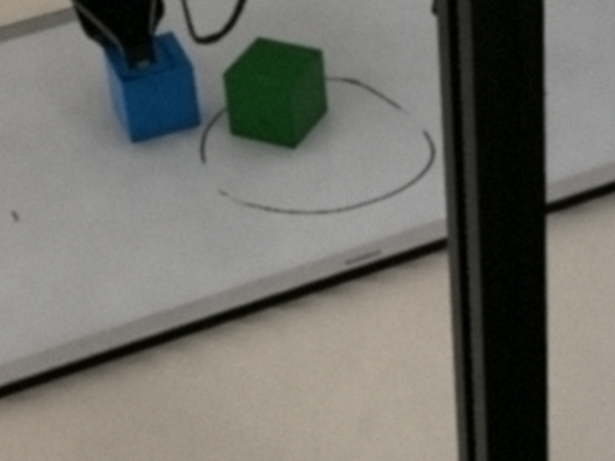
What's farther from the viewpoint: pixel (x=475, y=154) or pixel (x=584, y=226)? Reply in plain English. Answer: I'd go with pixel (x=584, y=226).
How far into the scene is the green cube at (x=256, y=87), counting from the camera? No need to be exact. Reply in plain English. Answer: Depth: 47 in.
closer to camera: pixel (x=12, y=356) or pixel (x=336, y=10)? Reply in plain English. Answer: The closer one is pixel (x=12, y=356).
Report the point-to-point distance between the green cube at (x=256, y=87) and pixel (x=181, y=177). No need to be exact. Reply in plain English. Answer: They're about 3 in apart.
